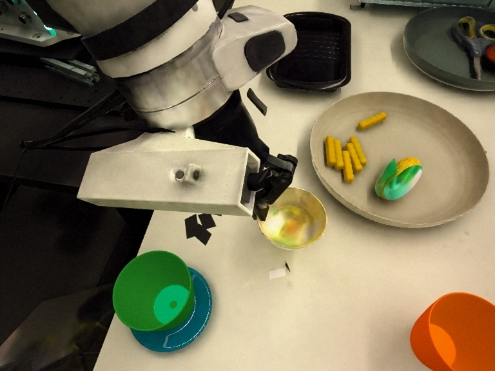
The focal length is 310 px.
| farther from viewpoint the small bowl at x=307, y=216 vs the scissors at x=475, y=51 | the scissors |
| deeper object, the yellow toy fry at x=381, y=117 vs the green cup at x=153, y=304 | the yellow toy fry |
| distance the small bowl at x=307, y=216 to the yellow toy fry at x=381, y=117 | 10 inches |
